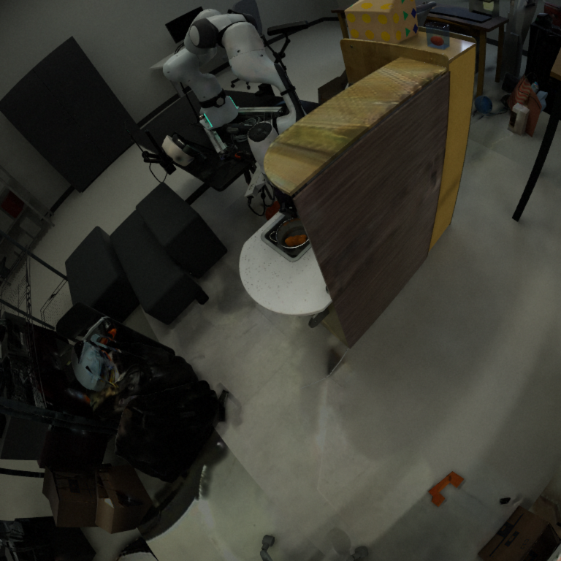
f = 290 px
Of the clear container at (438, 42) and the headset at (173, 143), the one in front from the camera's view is the clear container.
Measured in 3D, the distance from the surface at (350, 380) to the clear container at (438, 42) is 133 centimetres.
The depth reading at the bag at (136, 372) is 109 centimetres.
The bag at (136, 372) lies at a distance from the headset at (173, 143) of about 96 centimetres.
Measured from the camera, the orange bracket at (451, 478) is 85 centimetres away.
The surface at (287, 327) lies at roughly 143 centimetres from the camera.
